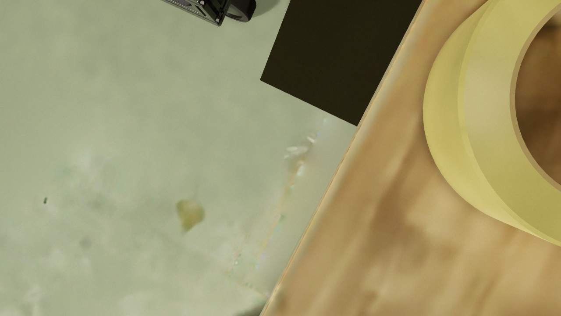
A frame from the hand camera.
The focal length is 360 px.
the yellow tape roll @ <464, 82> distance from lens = 128 mm
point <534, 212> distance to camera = 126 mm
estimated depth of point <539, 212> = 126 mm
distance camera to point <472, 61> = 127 mm
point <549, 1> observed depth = 123 mm
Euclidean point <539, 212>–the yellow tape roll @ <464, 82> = 53 mm
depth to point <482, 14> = 129 mm
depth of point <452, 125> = 137 mm
